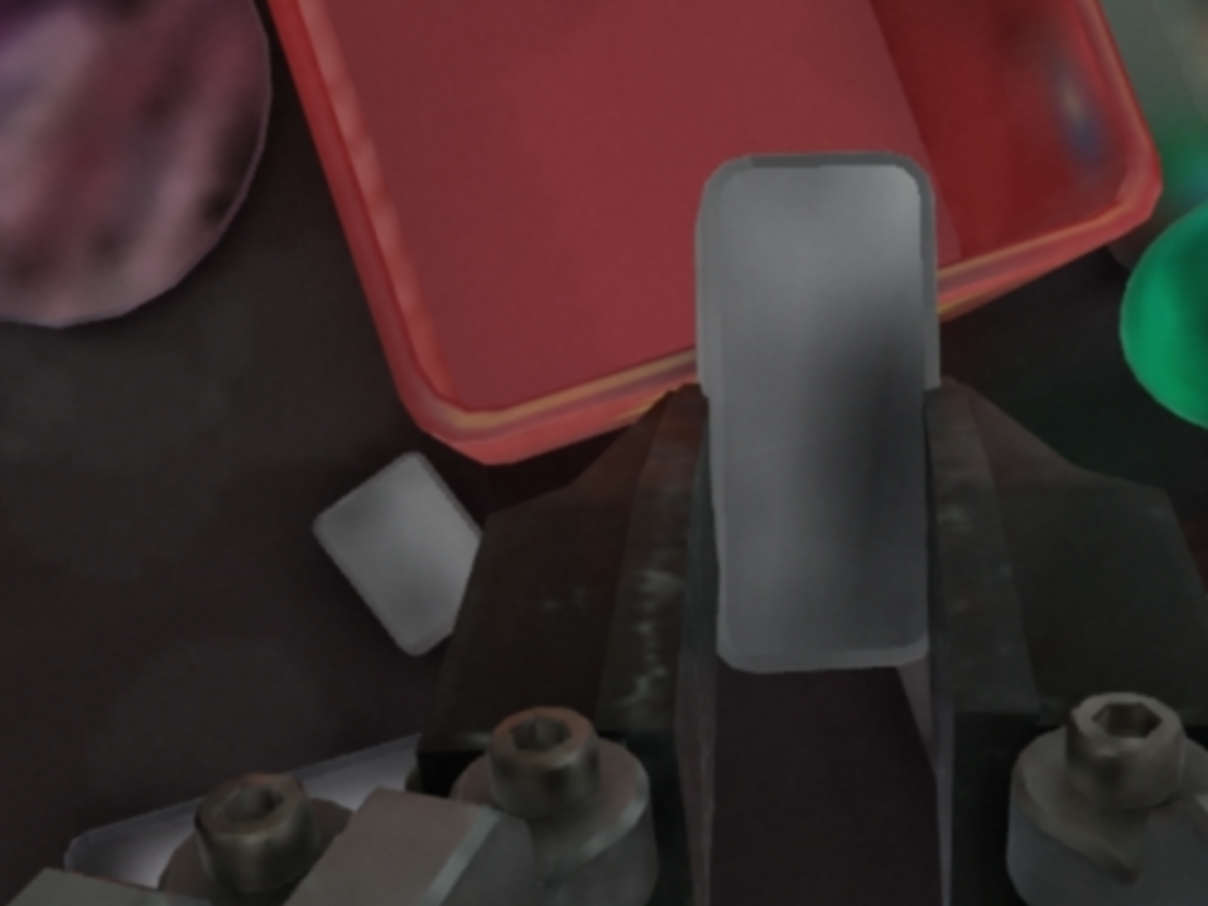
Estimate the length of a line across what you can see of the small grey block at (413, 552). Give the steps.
Physical span ≈ 1.7 cm
Opposite edges: (359, 593), (467, 512)
Span in pixels = √((467 − 359)² + (593 − 512)²) = 135 px
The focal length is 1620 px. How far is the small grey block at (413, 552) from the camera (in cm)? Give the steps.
Depth = focal length × physical span ÷ span in pixels = 1620 × 1.7 ÷ 135 = 20.4 cm
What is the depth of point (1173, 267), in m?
0.184
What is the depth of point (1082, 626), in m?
0.090
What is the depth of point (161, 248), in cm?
22.1
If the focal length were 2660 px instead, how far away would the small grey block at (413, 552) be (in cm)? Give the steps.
Depth = focal length × physical span ÷ span in pixels = 2660 × 1.7 ÷ 135 = 33.5 cm
